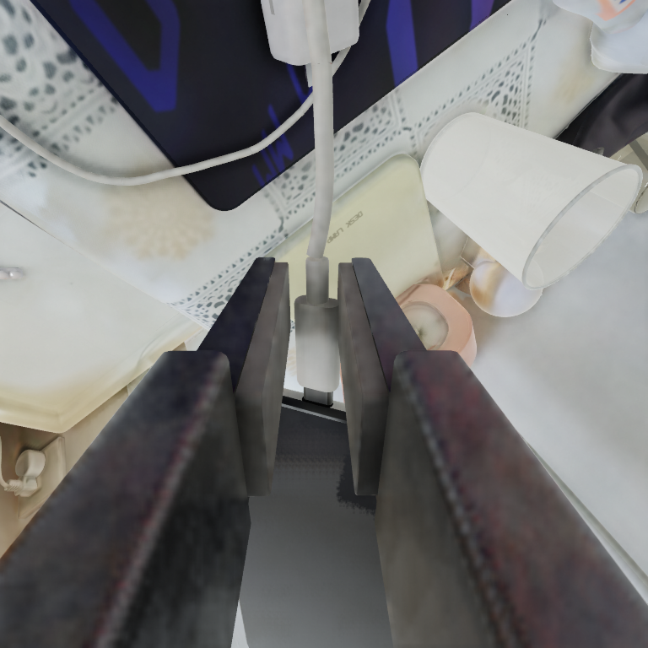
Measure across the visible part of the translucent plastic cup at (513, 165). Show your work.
True span ~ 13.5 cm
Opposite edges: (458, 116), (601, 244)
Apparent span = sqrt((601 - 458)**2 + (244 - 116)**2) = 192 px
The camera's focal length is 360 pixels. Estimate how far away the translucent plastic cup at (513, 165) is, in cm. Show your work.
Depth = focal length * true span / apparent span = 360 * 13.5 / 192 = 25.3 cm
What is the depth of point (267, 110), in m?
0.196
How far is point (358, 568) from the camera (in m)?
0.113
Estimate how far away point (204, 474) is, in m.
0.029
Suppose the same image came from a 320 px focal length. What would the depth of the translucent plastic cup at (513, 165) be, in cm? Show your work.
Depth = focal length * true span / apparent span = 320 * 13.5 / 192 = 22.5 cm
